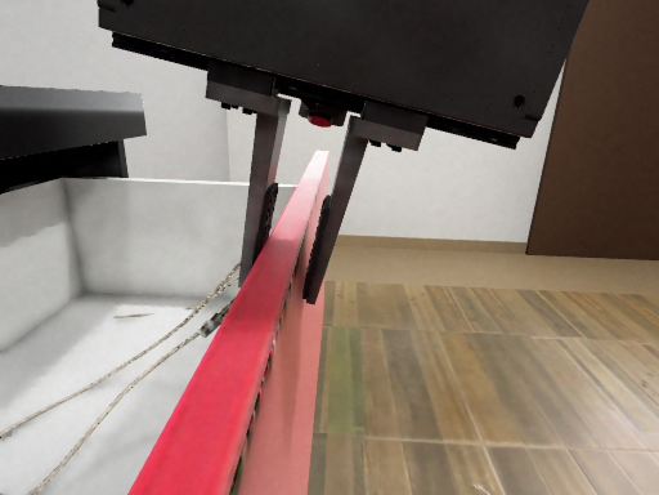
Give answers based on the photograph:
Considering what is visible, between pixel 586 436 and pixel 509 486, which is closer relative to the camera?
pixel 509 486

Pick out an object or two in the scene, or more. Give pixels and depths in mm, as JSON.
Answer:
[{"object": "mottled cylinder", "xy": [210, 324], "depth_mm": 206}]

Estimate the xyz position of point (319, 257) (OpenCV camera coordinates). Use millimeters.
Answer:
(-4, 4, 170)

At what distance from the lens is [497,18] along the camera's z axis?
0.429 feet

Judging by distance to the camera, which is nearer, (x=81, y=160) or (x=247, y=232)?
(x=247, y=232)

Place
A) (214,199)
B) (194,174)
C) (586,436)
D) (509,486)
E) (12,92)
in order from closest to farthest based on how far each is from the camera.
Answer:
(12,92) < (214,199) < (509,486) < (586,436) < (194,174)

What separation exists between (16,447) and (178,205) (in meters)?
0.303

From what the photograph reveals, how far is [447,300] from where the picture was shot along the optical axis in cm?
205.0

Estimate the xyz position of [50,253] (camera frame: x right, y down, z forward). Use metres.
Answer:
(-0.351, 0.007, 0.506)

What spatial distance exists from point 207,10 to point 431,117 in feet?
0.280

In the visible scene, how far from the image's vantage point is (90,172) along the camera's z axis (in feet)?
1.744

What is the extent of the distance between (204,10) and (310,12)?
35 mm

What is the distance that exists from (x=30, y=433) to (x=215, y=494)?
37.4cm

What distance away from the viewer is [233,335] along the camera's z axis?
10.7cm

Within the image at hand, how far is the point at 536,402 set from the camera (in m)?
1.359

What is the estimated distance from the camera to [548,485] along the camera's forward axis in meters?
1.062

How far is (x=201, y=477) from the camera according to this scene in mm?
67

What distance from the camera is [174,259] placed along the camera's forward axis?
554 mm
